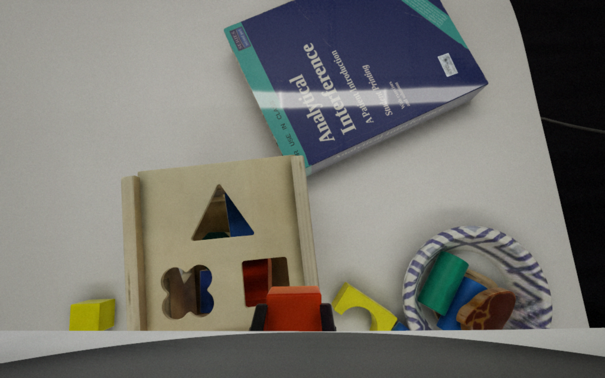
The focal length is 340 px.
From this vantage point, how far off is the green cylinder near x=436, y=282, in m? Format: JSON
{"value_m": 0.349}

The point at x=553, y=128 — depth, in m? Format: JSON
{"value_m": 1.190}

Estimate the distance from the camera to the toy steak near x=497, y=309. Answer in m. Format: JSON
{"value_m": 0.345}

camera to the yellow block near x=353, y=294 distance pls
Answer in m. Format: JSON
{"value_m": 0.352}

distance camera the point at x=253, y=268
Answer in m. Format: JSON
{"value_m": 0.327}

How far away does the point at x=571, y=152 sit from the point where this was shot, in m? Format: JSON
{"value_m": 1.177}

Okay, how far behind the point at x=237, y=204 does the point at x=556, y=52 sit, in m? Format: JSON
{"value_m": 0.968}

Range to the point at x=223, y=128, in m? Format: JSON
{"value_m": 0.410}

